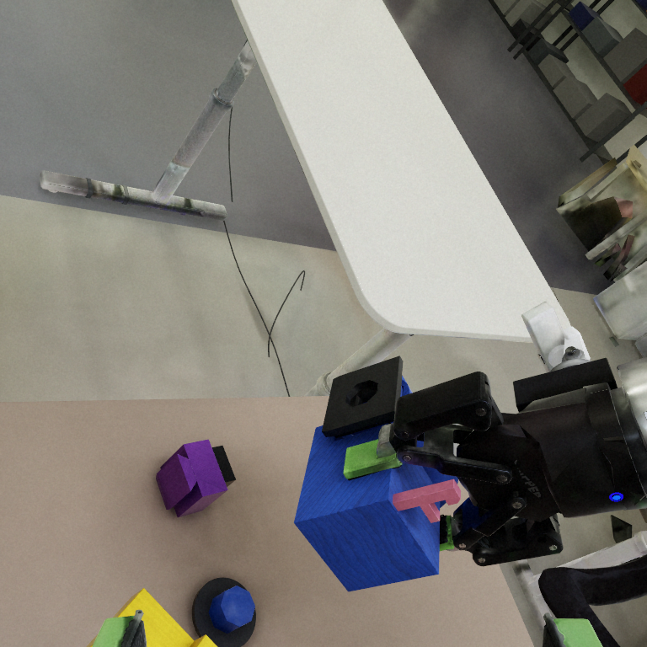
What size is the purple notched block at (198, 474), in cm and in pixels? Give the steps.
Actual size ≈ 6.9 cm
Endpoints: (160, 490), (229, 463)
Size in pixels = √((229 − 160)² + (490 − 463)²) = 74 px
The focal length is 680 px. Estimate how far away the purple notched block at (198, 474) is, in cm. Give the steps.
Distance = focal length × actual size / size in pixels = 680 × 6.9 / 74 = 63.4 cm
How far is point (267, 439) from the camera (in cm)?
75.2
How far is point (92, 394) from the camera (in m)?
1.69
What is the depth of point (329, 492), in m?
0.43
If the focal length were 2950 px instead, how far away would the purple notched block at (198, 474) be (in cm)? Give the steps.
Distance = focal length × actual size / size in pixels = 2950 × 6.9 / 74 = 275.1 cm
